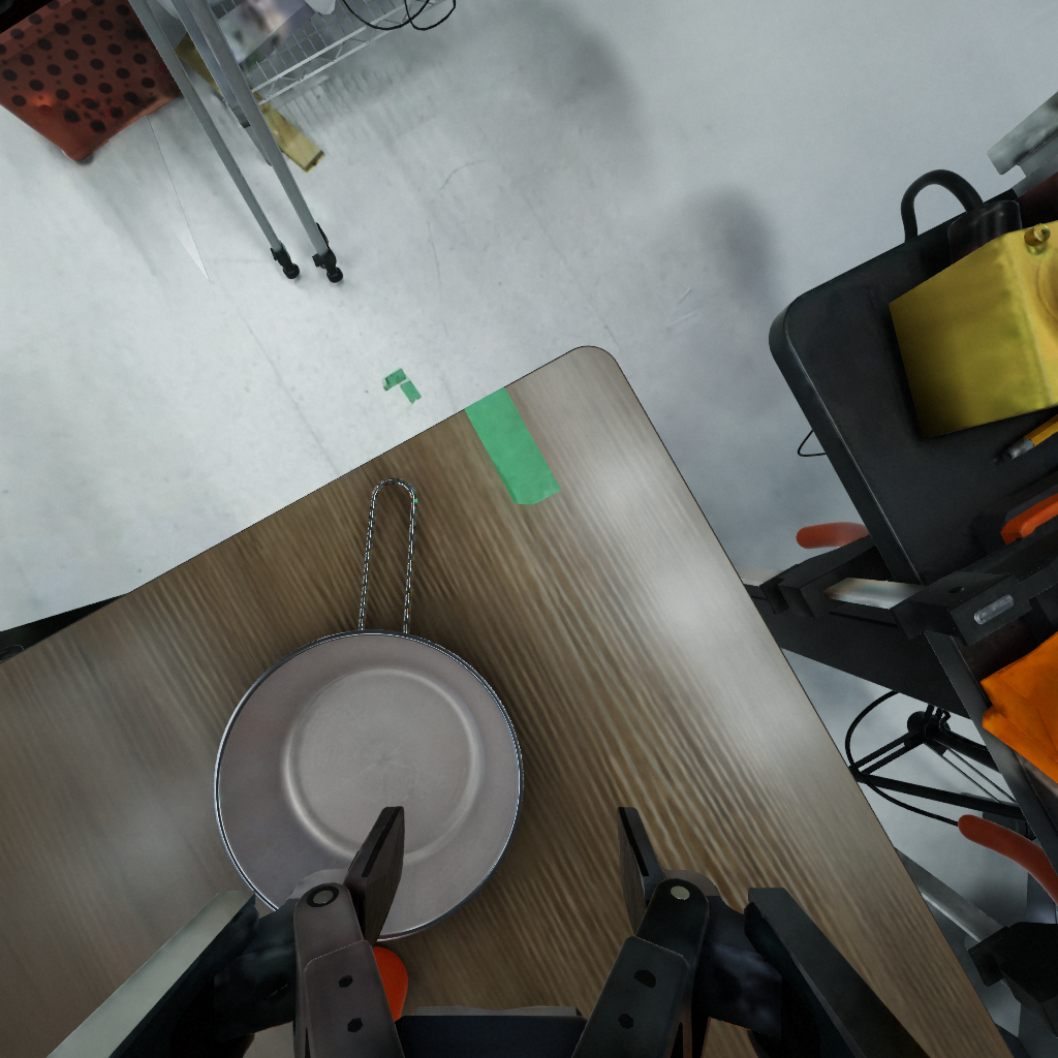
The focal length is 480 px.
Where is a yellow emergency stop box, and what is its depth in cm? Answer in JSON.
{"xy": [958, 367], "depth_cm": 21.9}
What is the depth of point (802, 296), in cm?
24.5
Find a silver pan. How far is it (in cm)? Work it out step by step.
Location: (426, 704)
Edges: (280, 659), (521, 810)
Apparent size = √((521 − 280)² + (810 − 659)²) = 284 px
Physical size ≈ 12.7 cm
Distance = focal length × physical size / apparent size = 480 × 12.7 / 284 = 21.5 cm
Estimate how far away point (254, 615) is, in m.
0.237
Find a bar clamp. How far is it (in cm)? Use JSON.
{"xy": [1023, 567], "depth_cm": 20.9}
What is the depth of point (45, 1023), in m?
0.228
